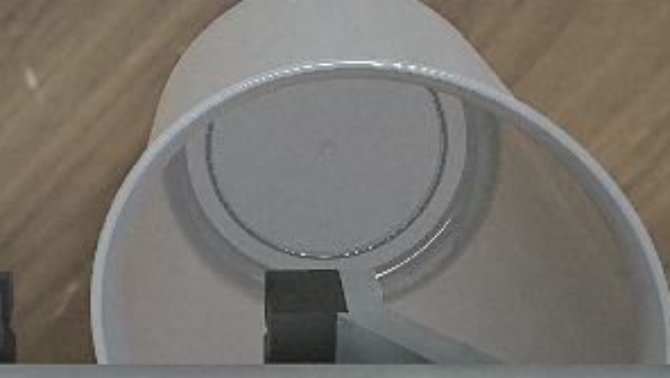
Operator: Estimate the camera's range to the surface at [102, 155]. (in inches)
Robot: 10.9 inches
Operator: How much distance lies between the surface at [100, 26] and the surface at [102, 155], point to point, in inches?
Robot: 1.0 inches
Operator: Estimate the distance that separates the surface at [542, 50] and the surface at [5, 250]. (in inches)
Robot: 4.4 inches
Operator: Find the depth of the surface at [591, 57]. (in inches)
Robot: 11.1 inches
